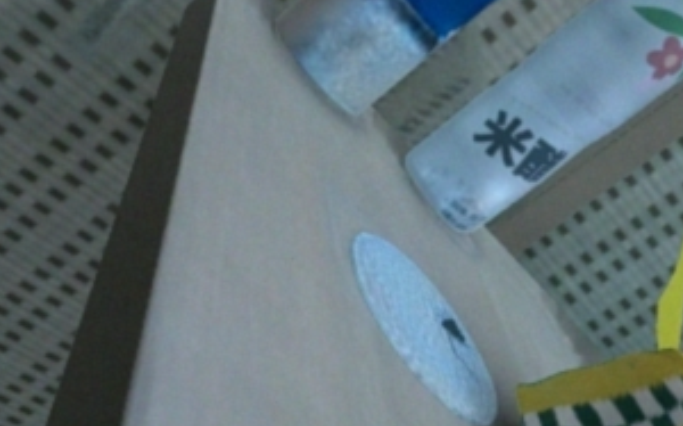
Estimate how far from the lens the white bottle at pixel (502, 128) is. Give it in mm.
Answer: 370
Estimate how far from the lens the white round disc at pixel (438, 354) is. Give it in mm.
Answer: 237
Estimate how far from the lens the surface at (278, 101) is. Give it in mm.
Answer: 286
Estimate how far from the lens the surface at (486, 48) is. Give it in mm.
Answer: 549
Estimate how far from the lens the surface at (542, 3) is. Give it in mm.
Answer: 535
